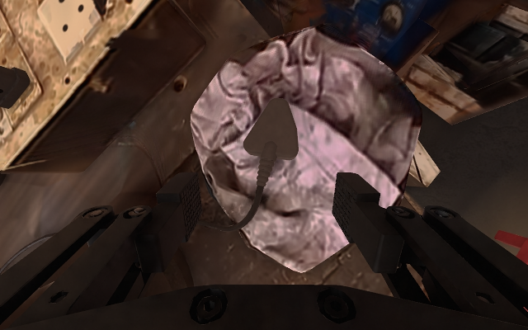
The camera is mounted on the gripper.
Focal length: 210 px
- the spot at pixel (165, 30) side relative to gripper (left/right): left
- lateral gap from the gripper to the spot at pixel (279, 79): right: 0.4 inches
- side shift to align with the spot at pixel (62, 132): left: 6.6 inches
- fingertips to the plug @ (266, 133) along approach axis: 2.2 inches
